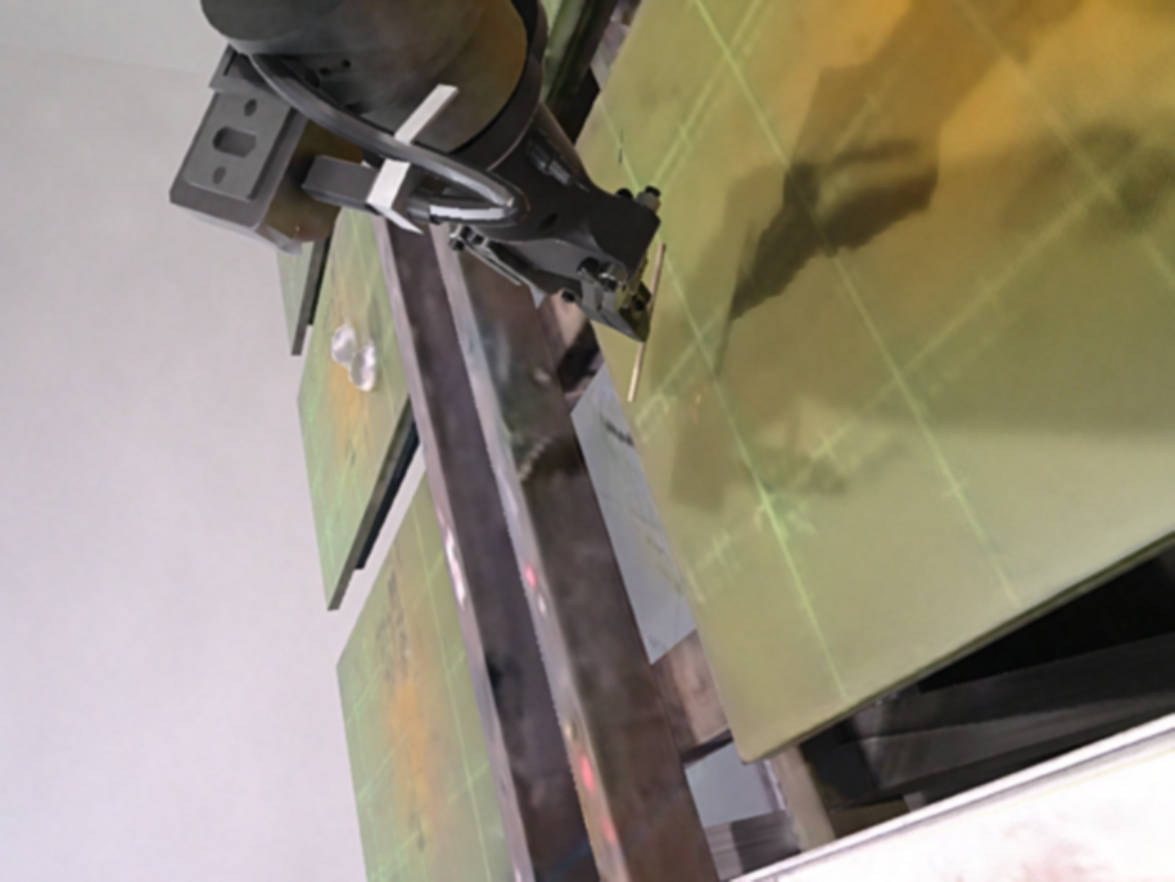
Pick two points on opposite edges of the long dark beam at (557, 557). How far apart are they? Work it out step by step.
Actual span ≈ 6.3 cm
Opposite edges: (520, 569), (610, 541)
Span in pixels = √((610 - 520)² + (569 - 541)²) = 94 px
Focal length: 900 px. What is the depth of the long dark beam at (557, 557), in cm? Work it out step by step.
Depth = focal length × actual span / span in pixels = 900 × 6.3 / 94 = 60.3 cm
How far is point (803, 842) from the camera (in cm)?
49.8
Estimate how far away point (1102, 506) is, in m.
0.286
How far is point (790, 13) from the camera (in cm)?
41.8
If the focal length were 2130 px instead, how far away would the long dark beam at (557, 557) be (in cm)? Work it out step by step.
Depth = focal length × actual span / span in pixels = 2130 × 6.3 / 94 = 142.8 cm
